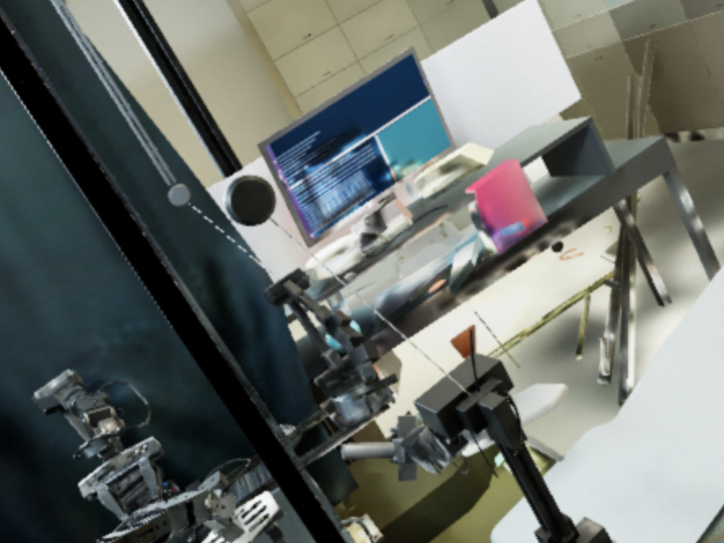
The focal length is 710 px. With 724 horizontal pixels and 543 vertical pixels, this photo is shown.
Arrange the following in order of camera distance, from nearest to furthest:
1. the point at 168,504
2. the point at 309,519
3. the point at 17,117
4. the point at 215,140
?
the point at 309,519 → the point at 215,140 → the point at 168,504 → the point at 17,117

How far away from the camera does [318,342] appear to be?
66.56 inches

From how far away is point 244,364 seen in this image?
1.819m

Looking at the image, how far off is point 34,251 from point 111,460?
59.8cm

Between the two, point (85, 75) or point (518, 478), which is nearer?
point (518, 478)

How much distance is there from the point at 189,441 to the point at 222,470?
0.123 m

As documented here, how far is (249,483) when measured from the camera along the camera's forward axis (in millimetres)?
1747

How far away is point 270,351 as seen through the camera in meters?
1.877

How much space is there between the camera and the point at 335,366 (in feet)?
5.572

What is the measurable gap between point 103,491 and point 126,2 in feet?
3.058

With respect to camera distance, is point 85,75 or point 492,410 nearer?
point 492,410

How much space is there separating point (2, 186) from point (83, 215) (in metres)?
0.183

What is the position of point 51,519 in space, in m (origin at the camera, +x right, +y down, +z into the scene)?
(-0.739, 0.589, 1.701)

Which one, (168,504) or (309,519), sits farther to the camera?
(168,504)

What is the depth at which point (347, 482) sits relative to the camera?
6.437ft

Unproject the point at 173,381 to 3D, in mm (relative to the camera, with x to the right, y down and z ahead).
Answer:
(-464, 269, 1752)

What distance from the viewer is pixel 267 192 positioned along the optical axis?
687 millimetres

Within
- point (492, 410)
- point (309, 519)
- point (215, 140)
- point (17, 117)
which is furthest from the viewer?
point (17, 117)

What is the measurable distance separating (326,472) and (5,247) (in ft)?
3.207

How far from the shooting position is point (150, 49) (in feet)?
2.098

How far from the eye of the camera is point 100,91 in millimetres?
1650

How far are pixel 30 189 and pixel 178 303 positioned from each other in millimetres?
1256

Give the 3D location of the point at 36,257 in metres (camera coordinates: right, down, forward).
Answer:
(-0.748, -0.032, 1.634)
